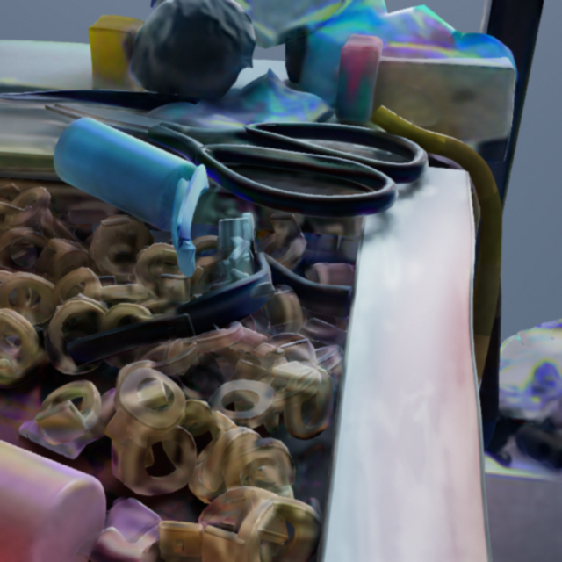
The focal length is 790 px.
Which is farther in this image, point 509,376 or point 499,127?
point 509,376

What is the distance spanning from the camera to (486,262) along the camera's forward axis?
40.9 centimetres

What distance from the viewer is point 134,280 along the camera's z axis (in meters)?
0.312

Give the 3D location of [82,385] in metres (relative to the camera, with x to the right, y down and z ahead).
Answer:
(-0.065, 0.034, 0.257)

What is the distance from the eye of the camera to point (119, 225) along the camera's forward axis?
31.8cm

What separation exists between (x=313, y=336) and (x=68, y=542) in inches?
5.26

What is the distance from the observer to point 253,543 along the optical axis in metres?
0.197

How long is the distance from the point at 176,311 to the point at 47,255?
88 millimetres

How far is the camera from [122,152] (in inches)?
12.87

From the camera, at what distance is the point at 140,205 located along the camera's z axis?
32.2 centimetres

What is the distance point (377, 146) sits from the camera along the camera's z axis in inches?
15.43

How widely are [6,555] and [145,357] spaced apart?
86mm

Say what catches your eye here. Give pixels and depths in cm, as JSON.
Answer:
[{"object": "black scissors", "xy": [385, 176], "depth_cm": 33.9}, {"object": "blue hollow cylinder", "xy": [80, 164], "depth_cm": 33.3}]

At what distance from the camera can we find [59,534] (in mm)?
195

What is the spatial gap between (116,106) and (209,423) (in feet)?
0.847

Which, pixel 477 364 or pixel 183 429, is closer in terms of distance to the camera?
pixel 183 429

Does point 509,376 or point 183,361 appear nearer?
point 183,361

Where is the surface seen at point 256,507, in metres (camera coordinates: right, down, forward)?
(-0.006, 0.059, 0.204)
